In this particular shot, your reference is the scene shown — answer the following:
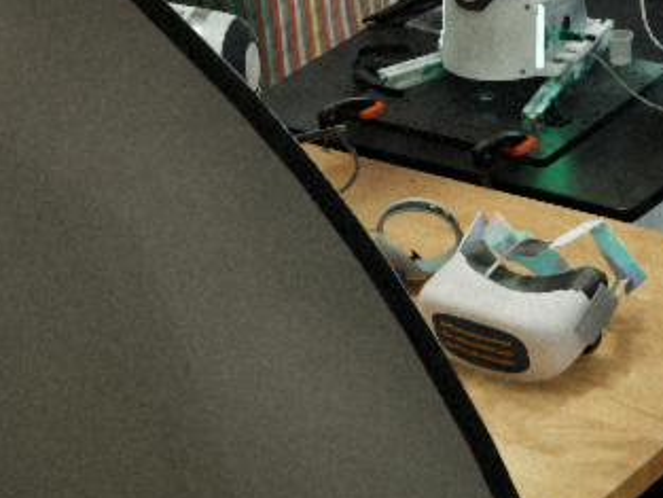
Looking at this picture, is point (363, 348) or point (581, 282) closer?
point (363, 348)

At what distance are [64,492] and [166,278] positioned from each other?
286mm

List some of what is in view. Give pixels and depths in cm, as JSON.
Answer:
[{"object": "white headset", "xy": [467, 306], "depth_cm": 227.5}]

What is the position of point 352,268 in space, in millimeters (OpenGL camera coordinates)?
(14, -12, -1518)

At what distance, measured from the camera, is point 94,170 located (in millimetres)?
1663

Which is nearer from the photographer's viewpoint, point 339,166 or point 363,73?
point 339,166

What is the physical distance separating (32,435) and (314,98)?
46.81 inches

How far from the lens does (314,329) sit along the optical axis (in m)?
1.570

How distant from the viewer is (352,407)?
157.7 centimetres

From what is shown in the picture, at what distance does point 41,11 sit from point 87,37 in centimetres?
4.6

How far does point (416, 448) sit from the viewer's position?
5.084 ft

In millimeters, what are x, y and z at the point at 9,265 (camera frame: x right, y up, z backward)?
(-242, -13, -1786)

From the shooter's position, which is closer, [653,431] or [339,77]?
[653,431]

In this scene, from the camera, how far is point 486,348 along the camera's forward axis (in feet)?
7.475

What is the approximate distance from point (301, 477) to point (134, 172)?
24.2cm

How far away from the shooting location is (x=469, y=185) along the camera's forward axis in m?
2.712

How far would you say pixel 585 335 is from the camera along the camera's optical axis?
226.3 cm

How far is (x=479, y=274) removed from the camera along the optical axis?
90.86 inches
